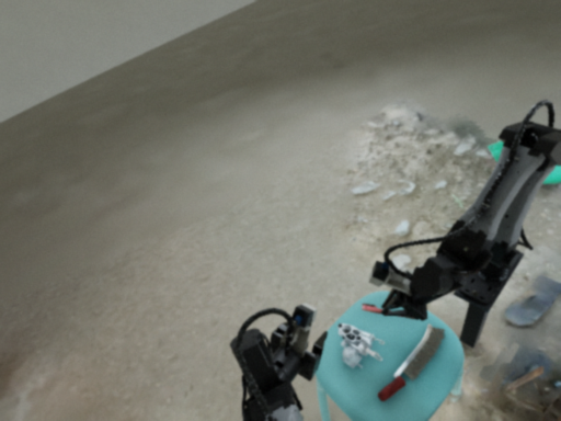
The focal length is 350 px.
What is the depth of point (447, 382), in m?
0.753
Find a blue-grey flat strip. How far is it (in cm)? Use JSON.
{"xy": [536, 302], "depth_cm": 118.7}
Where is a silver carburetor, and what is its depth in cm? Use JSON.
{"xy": [352, 338], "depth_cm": 82.3}
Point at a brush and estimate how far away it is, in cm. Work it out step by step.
Location: (399, 380)
Endpoints: (390, 397), (440, 328)
Span in the image = sqrt((440 - 390)^2 + (397 - 328)^2) = 85 px
Actual span: about 20.0 cm
Distance = focal length * actual span / span in the image = 350 * 20.0 / 85 = 82.4 cm
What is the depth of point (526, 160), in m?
0.633
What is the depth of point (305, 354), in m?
0.662
